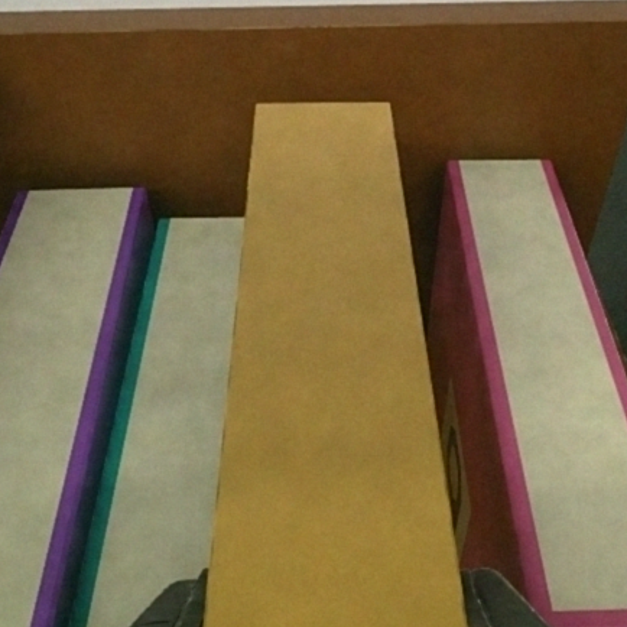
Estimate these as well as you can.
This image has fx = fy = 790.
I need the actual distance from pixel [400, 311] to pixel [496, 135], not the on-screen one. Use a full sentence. Pixel [400, 311] and pixel [496, 135] are 98 mm apart.
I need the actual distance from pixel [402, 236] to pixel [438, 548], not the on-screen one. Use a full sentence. Pixel [402, 236] and pixel [438, 548] are 48 mm apart.
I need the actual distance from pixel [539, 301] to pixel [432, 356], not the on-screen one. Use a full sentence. Pixel [539, 301] and pixel [432, 356] are 70 mm apart.
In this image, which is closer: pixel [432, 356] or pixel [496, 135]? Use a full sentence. Between pixel [432, 356] and pixel [496, 135], the one closer to the camera is pixel [496, 135].
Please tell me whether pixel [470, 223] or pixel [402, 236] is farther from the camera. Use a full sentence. Looking at pixel [470, 223] and pixel [402, 236], the one further back is pixel [470, 223].
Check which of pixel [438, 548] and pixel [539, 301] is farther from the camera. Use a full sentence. Given pixel [438, 548] and pixel [539, 301], the farther one from the lens is pixel [539, 301].
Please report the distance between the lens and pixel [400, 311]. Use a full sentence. Pixel [400, 311] appears at a camera distance of 101 mm.
